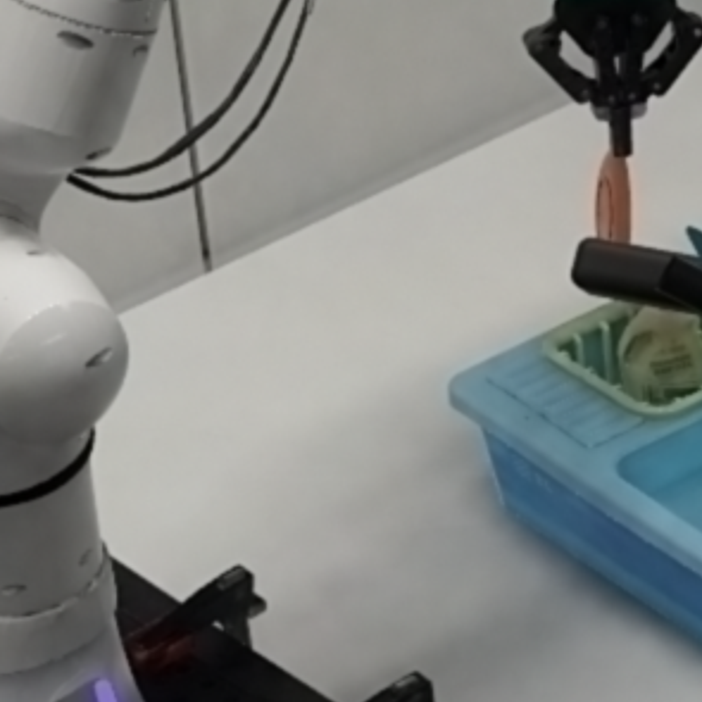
What's the range from the camera to pixel (536, 265) in feet? -> 13.5
Say the depth of pixel (460, 139). Answer in feet. -> 14.1
Guess how far pixel (653, 1) is from the lens. Answer in feet. -> 11.9
So how far is pixel (408, 186) from pixel (296, 327) in feet? -> 0.7
What's the camera's distance to pixel (296, 327) in feet? -> 13.4
Quick check: how far is pixel (472, 596) from pixel (653, 1) in feet? -> 1.5
